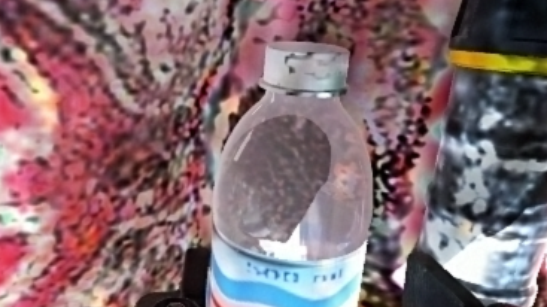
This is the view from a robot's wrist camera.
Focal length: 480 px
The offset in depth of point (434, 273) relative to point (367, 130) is -4.7 centimetres.
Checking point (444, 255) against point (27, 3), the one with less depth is point (27, 3).
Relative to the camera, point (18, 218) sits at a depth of 13.4 centimetres.
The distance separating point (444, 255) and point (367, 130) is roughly 5.5 centimetres.
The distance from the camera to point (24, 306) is 14.6 centimetres.
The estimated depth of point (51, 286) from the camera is 14.9 centimetres.
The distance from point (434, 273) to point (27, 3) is 13.7 centimetres.
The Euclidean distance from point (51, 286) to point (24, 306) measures 1.0 centimetres.
